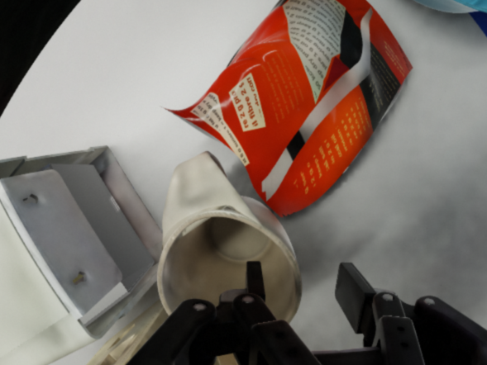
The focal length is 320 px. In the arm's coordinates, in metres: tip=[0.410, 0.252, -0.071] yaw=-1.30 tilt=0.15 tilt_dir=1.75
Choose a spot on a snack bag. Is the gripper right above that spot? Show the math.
Snack bag: pixel (268, 107)
Where the gripper would land: (297, 269)
Error right in the picture ≈ -0.022 m
Error up in the picture ≈ 0.090 m
Picture right, in the arm's axes = (cos(yaw), sin(yaw)) = (cos(-1.30), sin(-1.30)) = (0.267, -0.964)
Picture up, in the arm's axes = (-sin(yaw), cos(yaw)) = (0.964, 0.267)
Move = error right × picture right + error up × picture up = -0.022 × (0.267, -0.964) + 0.090 × (0.964, 0.267) = (0.081, 0.045) m
Goal = tip + move = (0.410, 0.252) + (0.081, 0.045) = (0.491, 0.297) m
Distance to move = √(0.081² + 0.045²) = 0.093 m
Lined up (within 0.02 m)? 0.093 ≥ 0.02, so no
